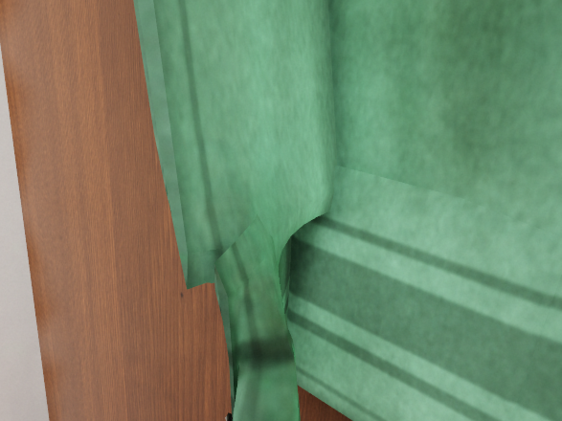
Input: distance from camera to the surface at (418, 102)? Report lengths in cm. A rough figure will do. Answer in a sentence.
Output: It's 11 cm away.
Input: What's the depth to the surface at (301, 158)? Report lengths in cm. A rough figure will do. Answer in a sentence.
Output: That's 11 cm.
Input: Estimate the distance that separates the surface at (409, 232) and the surface at (418, 102). Report lengths in cm. A rough figure will do. Answer in a sentence.
Output: I'd say 3 cm.
Input: Say the depth of the surface at (55, 192). Report lengths in cm. A rough figure will do. Tell me briefly.
Output: 30 cm from the camera.
Input: Estimate the camera's range to the surface at (214, 215). Report lengths in cm. A rough figure will do. Answer in a sentence.
Output: It's roughly 8 cm from the lens.
Input: Tell me the distance between the camera and the surface at (409, 232). Report lengths in cm. A rough figure will do. Tell me briefly.
Output: Around 12 cm.
Input: What distance is the surface at (489, 45) from the camera at? Report lengths in cm. A rough figure will do. Tell me briefly.
Output: Close to 10 cm.
